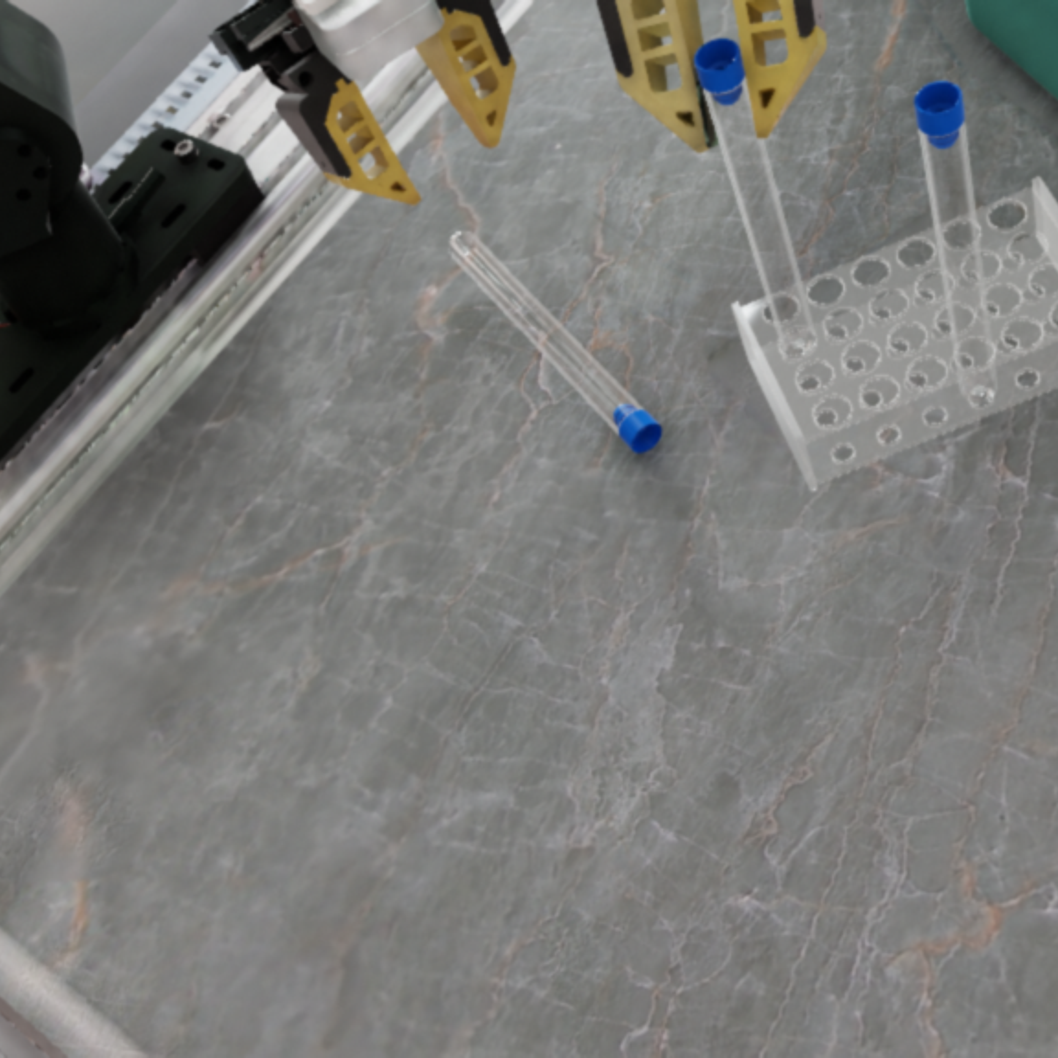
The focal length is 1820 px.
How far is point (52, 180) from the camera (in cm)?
78.6
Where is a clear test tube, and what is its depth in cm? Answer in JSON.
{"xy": [761, 212], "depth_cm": 64.3}
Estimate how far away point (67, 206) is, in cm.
81.8
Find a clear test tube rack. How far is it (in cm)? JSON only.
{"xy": [799, 408], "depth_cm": 69.5}
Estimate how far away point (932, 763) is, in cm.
63.7
